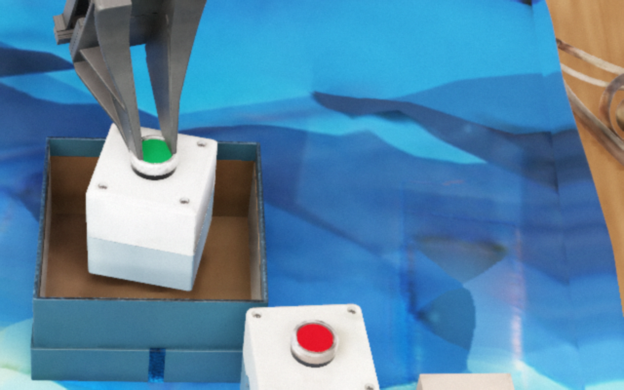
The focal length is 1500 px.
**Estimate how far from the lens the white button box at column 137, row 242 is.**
94.4 cm

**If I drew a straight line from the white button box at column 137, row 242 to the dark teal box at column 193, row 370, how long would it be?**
9.3 cm

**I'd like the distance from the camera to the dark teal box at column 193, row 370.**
96.8 cm

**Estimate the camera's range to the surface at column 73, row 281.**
102.0 cm

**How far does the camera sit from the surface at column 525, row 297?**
106.2 cm

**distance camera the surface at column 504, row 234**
110.4 cm

